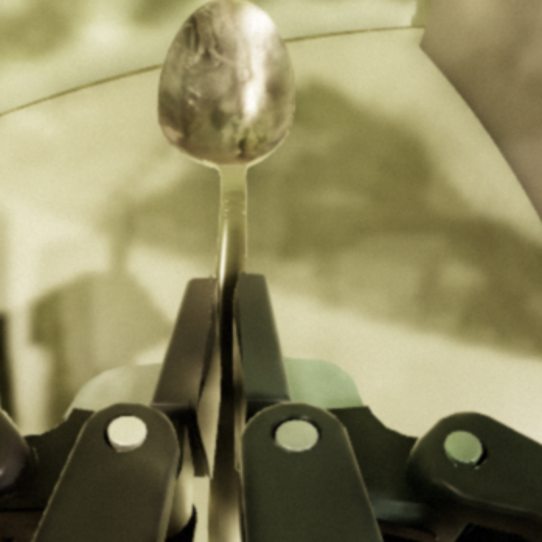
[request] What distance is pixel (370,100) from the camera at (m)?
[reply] Its depth is about 0.147 m.
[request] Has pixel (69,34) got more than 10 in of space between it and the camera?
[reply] No
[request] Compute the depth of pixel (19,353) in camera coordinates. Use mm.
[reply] Around 102 mm.
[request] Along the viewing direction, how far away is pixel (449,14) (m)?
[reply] The depth is 0.132 m.
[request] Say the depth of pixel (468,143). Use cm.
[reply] Roughly 14.2 cm from the viewpoint.
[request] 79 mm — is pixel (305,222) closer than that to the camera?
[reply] No
